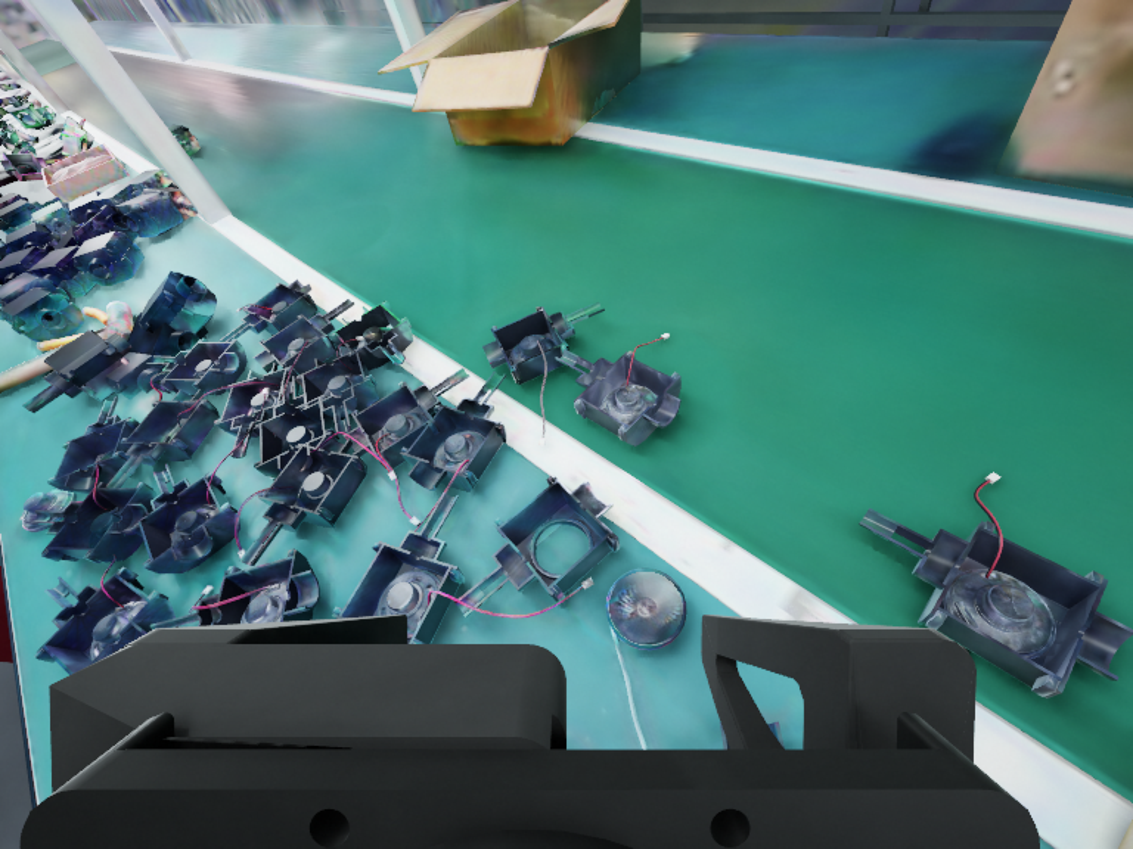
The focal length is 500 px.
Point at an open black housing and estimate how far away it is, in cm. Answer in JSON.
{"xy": [406, 590], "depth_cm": 33.6}
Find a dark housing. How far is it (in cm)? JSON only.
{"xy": [443, 453], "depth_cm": 42.0}
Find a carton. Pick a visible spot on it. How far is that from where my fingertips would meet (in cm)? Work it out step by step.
Where the fingertips would meet: pixel (554, 636), depth ≈ 15.3 cm
Carton: pixel (496, 59), depth ≈ 70.4 cm
Ahead = object depth - fingertip depth = 70.4 - 15.3 = 55.1 cm
Right of the fingertips ≈ -9.5 cm
Down from the fingertips ≈ -57.8 cm
Distance = √(ahead² + right² + down²) = √(55.1² + (-9.5)² + (-57.8)²) = 80.4 cm
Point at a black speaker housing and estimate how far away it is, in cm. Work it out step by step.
Position in the image: (626, 394)
Edge pixels: (573, 402), (681, 384)
Size in the image = √((681 - 573)² + (402 - 384)²) = 109 px
Physical size ≈ 8.7 cm
Depth = focal length · physical size / size in the image = 500 · 8.7 / 109 = 39.9 cm
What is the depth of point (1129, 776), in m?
0.230
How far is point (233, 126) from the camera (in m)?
1.265
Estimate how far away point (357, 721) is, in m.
0.062
